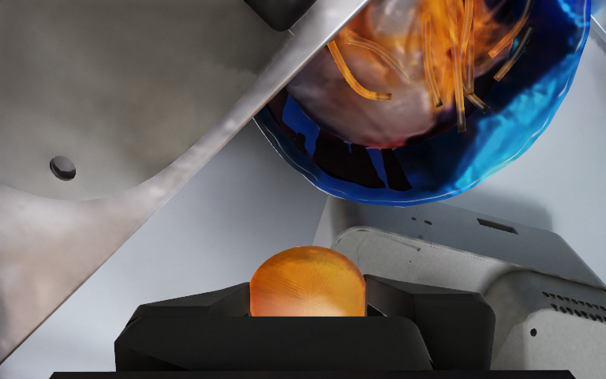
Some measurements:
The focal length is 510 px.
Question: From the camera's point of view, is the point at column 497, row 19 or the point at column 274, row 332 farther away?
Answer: point at column 497, row 19

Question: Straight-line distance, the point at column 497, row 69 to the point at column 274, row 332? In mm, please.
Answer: 620

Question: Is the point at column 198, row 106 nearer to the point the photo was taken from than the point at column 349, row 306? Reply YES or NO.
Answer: NO.

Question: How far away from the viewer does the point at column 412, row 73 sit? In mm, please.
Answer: 606

